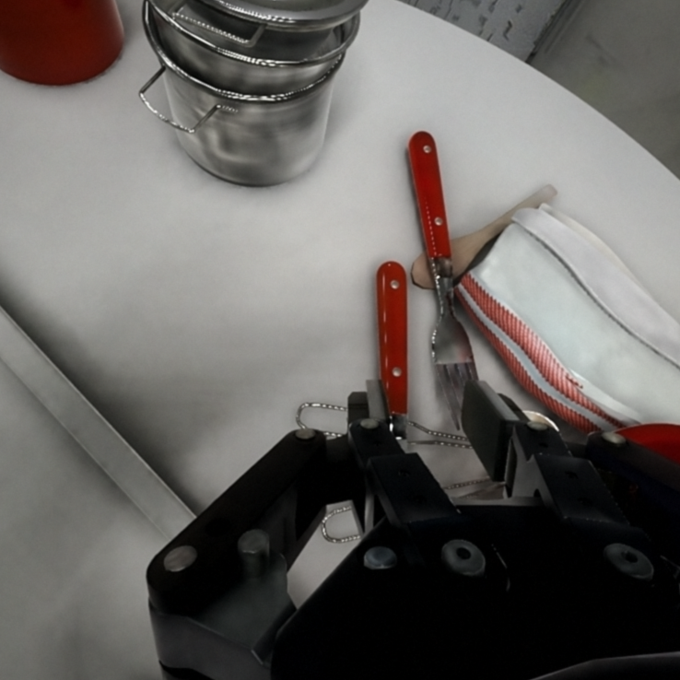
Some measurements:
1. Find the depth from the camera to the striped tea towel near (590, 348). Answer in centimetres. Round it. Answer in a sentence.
The striped tea towel near (590, 348) appears at a camera distance of 23 centimetres.
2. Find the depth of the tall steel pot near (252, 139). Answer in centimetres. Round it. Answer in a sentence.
The tall steel pot near (252, 139) appears at a camera distance of 22 centimetres.
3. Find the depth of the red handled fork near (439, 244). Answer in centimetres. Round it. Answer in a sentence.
The red handled fork near (439, 244) appears at a camera distance of 25 centimetres.
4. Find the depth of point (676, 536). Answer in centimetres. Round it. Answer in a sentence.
Point (676, 536) appears at a camera distance of 10 centimetres.
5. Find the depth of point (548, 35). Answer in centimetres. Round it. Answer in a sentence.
Point (548, 35) appears at a camera distance of 89 centimetres.
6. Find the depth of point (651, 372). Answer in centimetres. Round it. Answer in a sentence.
Point (651, 372) appears at a camera distance of 23 centimetres.
